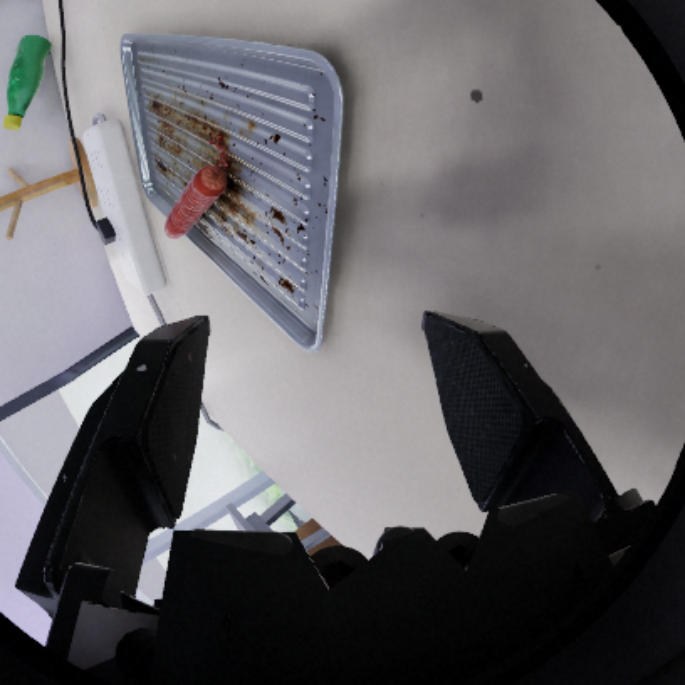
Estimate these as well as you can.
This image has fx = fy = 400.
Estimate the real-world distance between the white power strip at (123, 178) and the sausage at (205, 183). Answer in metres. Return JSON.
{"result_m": 0.186}

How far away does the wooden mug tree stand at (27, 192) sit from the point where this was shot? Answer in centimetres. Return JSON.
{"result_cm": 43.2}

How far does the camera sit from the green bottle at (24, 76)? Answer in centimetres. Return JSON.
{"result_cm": 34.9}

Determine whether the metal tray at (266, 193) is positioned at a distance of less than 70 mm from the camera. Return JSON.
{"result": false}

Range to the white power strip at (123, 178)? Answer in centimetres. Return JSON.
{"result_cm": 29.3}

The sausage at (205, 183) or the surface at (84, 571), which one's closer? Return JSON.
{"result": "surface at (84, 571)"}

